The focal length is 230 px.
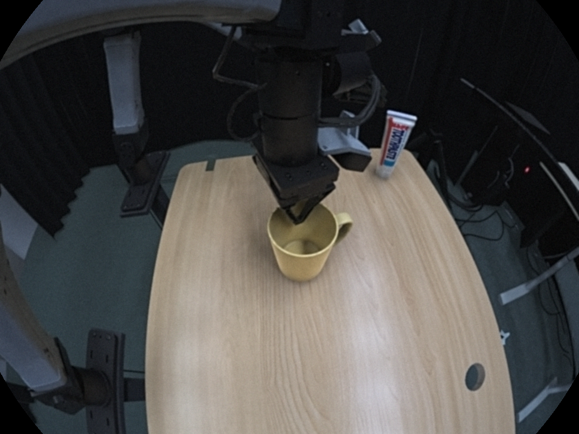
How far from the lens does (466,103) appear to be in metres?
0.976

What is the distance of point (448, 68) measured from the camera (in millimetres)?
927

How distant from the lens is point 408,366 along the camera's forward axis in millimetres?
244

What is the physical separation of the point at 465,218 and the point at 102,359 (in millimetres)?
1711

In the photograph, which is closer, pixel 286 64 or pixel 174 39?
pixel 286 64

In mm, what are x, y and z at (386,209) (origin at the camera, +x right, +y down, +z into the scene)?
(190, -14, 416)

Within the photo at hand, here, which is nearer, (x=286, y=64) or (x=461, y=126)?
(x=286, y=64)

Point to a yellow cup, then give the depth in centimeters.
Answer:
[314, 240], 35.9 centimeters

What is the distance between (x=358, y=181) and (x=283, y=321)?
318 mm

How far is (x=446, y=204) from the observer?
115.6cm

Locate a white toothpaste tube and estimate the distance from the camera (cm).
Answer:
(396, 128), 37.3 cm

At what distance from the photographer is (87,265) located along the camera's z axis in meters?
0.979

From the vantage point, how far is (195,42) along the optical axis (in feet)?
3.134

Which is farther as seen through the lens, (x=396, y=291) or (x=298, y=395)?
(x=396, y=291)

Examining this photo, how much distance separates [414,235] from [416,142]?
1072mm

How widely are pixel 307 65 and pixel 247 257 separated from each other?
11.59 inches

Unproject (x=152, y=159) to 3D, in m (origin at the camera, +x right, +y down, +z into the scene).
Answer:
(-0.358, -0.151, 0.504)

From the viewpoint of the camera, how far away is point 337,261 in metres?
0.354

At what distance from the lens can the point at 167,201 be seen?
1.814 feet
